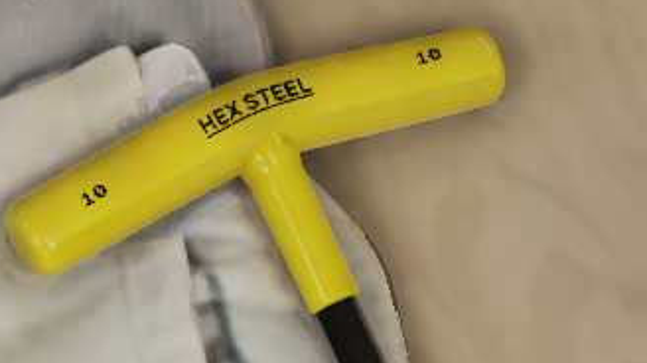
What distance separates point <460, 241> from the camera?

It's about 0.69 m away.

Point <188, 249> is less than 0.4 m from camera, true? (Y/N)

N

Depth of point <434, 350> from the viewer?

I'd estimate 0.68 m.

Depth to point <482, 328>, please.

It's 0.68 m away.

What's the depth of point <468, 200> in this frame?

About 0.69 m.

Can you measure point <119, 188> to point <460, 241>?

Estimated: 0.09 m.

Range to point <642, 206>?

The camera is 0.69 m from point <642, 206>.

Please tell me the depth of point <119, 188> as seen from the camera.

0.65 m, roughly.

